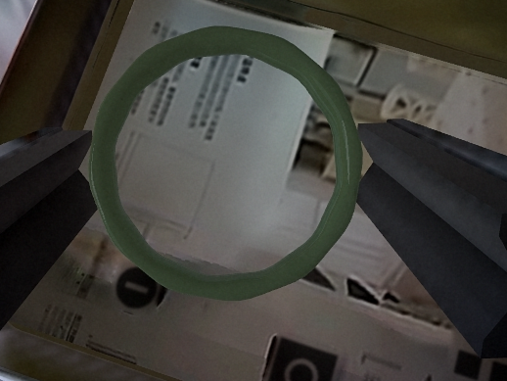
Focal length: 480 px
how wide would u say the green bangle at (249, 288) is
Tell me briefly.
Close to 2.6 in.

How far back from the lens is the green bangle at (249, 288)? Answer in a sentence.
That's 4.7 in.

